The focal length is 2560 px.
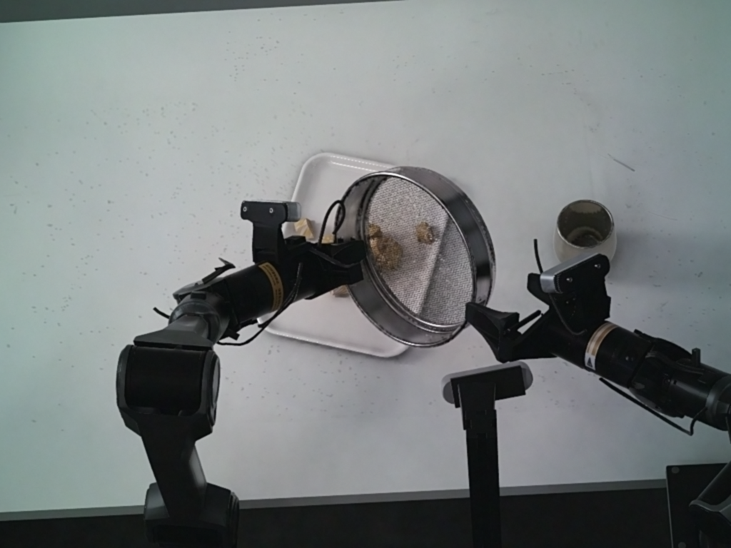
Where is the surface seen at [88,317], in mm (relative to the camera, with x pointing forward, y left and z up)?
(3105, 335, -52)

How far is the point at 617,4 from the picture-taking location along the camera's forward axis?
3.281 metres

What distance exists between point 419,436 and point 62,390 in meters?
0.432

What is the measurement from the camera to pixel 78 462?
3.010 m

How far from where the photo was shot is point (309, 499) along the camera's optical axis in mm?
2976

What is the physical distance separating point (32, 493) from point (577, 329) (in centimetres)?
70.7

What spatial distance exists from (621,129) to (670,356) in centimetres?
60.3

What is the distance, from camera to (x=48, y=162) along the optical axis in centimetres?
321.7

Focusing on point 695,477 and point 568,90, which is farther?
point 568,90

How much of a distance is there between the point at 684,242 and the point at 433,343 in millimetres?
408

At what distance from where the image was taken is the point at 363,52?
10.725 ft

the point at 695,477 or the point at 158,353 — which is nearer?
the point at 158,353

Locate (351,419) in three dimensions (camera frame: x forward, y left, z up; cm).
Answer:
(301.6, 1.6, -17.1)

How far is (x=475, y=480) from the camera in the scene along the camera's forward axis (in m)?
2.527

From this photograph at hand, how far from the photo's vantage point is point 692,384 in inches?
102.66

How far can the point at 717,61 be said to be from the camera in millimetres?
3229

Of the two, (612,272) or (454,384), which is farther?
(612,272)
